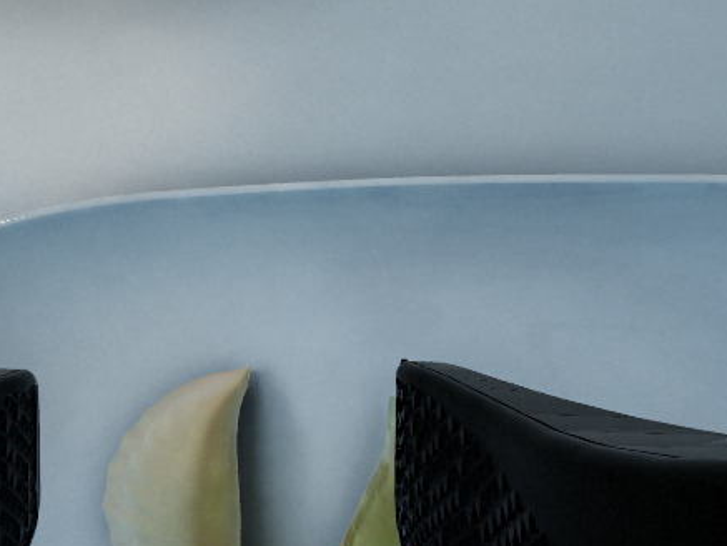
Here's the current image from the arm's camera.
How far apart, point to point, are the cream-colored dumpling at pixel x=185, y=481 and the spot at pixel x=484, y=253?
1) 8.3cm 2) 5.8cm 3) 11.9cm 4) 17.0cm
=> 1) 8.3cm
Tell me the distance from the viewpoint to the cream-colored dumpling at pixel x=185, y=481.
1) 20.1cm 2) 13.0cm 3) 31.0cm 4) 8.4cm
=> 2) 13.0cm
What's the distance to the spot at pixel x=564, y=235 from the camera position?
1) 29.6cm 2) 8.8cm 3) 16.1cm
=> 3) 16.1cm
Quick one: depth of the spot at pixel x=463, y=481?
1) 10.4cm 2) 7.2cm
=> 2) 7.2cm
